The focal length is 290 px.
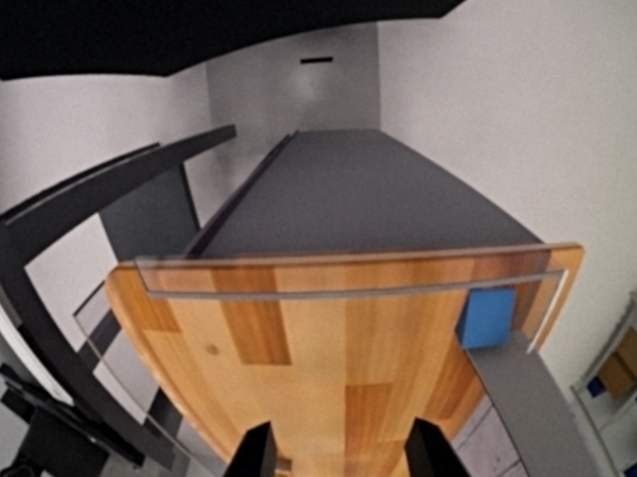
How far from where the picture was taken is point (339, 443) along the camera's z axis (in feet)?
0.682

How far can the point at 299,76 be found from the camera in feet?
2.228

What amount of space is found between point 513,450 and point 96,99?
1.213 metres

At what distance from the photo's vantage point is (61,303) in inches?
44.64

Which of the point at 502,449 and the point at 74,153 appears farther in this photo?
the point at 74,153

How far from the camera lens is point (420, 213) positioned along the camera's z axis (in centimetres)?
19.4

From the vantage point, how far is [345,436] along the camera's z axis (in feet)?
0.657

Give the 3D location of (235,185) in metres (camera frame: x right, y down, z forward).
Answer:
(-0.249, -0.160, 0.827)

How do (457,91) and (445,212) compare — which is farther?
(457,91)

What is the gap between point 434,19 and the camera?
580 millimetres

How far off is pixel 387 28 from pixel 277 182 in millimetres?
641

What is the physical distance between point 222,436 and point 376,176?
300 millimetres

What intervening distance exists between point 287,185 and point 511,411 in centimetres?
25.2

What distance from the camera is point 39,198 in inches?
13.29

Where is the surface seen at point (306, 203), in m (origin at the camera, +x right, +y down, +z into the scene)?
(-0.010, -0.028, 0.224)

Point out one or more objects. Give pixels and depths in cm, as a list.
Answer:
- transparent guard panel [358, 294]: 9.9 cm
- blue block [482, 311]: 12.5 cm

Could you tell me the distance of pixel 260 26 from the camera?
0.487 metres

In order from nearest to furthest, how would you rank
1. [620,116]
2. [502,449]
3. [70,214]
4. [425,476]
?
[425,476]
[502,449]
[70,214]
[620,116]
